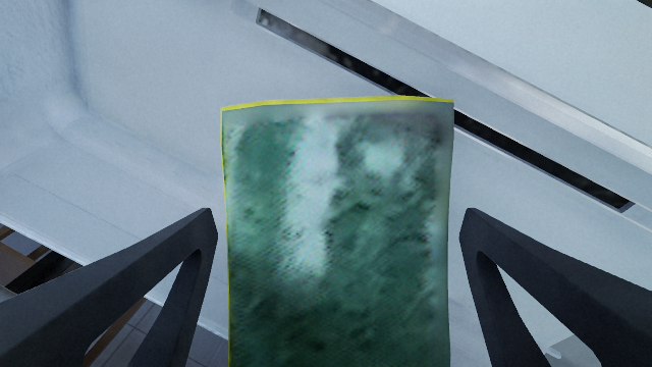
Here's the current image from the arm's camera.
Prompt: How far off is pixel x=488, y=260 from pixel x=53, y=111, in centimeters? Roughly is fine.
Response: ~21 centimeters.

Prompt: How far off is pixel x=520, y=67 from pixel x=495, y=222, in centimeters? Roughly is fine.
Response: ~5 centimeters.

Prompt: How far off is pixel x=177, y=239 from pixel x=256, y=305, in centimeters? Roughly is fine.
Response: ~4 centimeters.

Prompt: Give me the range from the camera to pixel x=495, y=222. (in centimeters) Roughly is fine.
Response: ~10 centimeters.

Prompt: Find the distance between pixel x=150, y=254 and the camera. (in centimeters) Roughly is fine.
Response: ~8 centimeters.

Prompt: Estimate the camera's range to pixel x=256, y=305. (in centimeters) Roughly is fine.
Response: ~11 centimeters.

